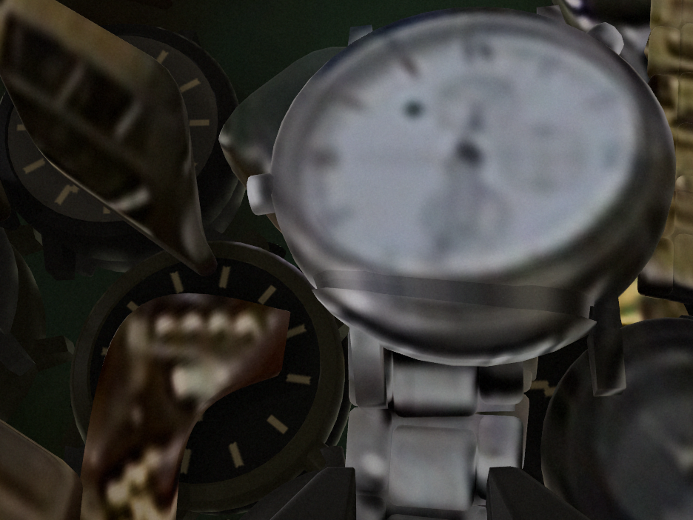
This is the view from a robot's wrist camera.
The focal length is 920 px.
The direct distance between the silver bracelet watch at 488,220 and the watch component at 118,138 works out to 5.5 cm.
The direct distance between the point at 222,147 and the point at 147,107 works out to 1.1 cm.
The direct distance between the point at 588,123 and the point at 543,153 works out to 0.6 cm.
